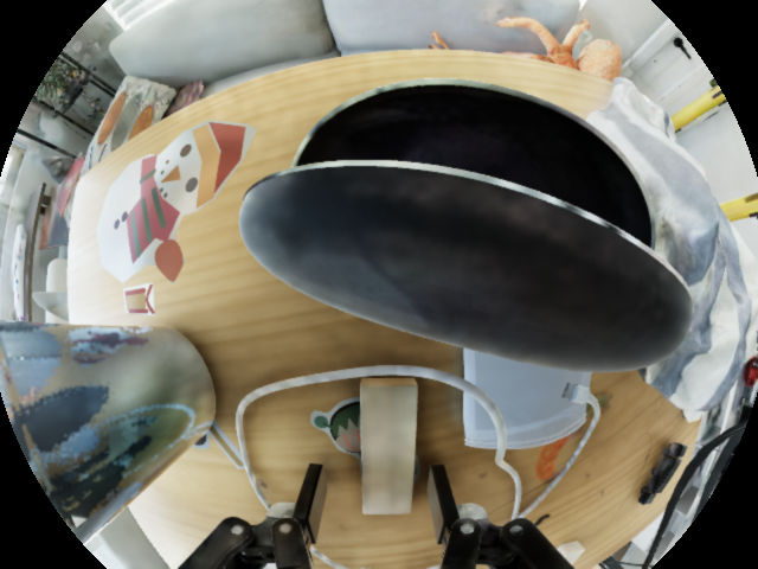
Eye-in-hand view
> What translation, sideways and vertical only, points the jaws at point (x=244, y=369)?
left: 6.7 centimeters and up: 5.4 centimeters
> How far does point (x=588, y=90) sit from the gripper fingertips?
31.1 centimeters
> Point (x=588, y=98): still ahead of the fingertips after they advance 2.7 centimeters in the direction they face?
yes
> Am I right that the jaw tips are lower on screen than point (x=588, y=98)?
yes
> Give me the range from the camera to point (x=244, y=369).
12.1 centimeters
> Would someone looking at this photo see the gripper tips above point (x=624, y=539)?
yes
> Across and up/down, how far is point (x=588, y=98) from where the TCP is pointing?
right: 16.7 centimeters and up: 24.3 centimeters
